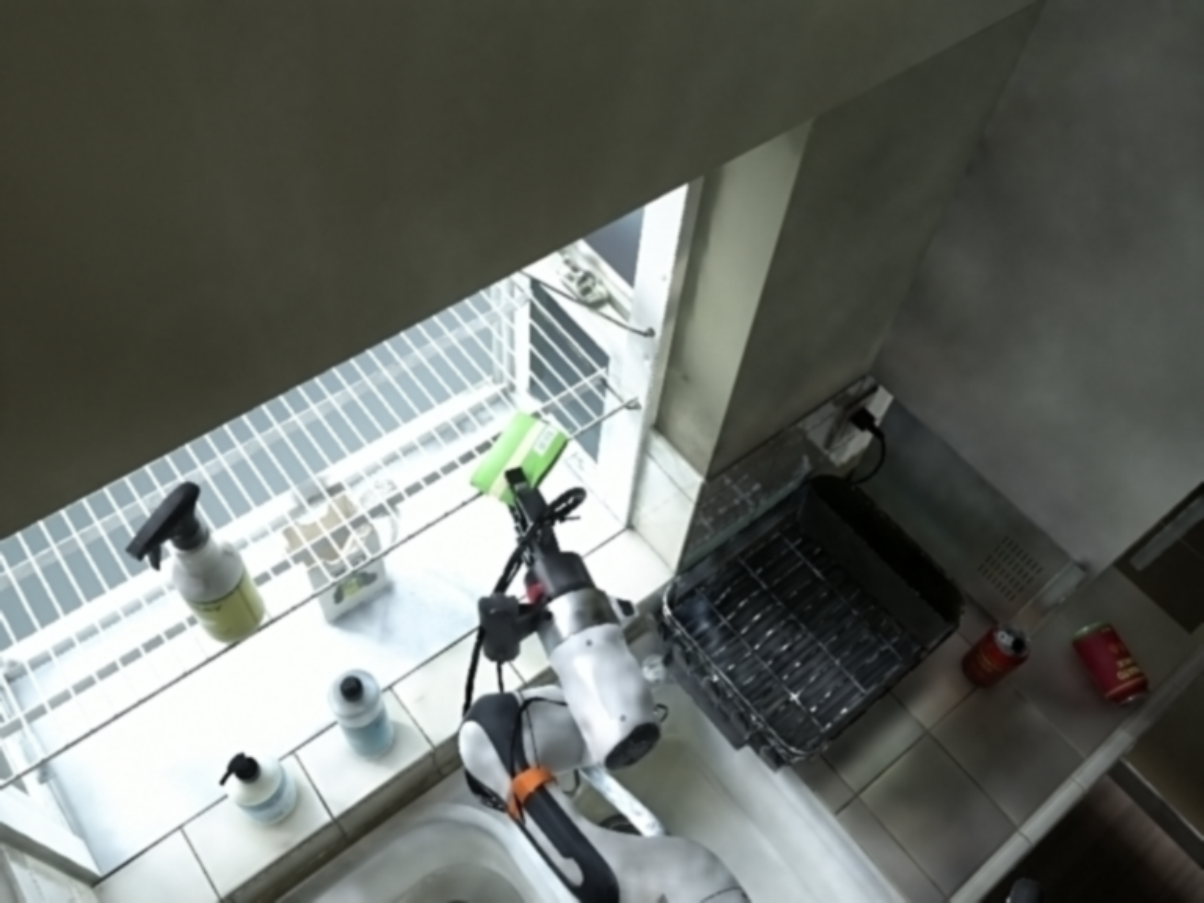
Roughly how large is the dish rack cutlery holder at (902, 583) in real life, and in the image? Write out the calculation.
Actual size ≈ 29.4 cm
Opposite edges: (807, 486), (950, 629)
Apparent size = √((950 - 807)² + (629 - 486)²) = 202 px
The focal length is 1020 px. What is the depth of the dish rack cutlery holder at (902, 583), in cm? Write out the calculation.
Depth = focal length × actual size / apparent size = 1020 × 29.4 / 202 = 148.5 cm
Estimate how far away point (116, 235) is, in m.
0.489
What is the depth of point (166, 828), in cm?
130.6
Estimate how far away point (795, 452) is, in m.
1.484
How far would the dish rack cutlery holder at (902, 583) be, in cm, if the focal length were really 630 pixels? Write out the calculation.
Depth = focal length × actual size / apparent size = 630 × 29.4 / 202 = 91.7 cm
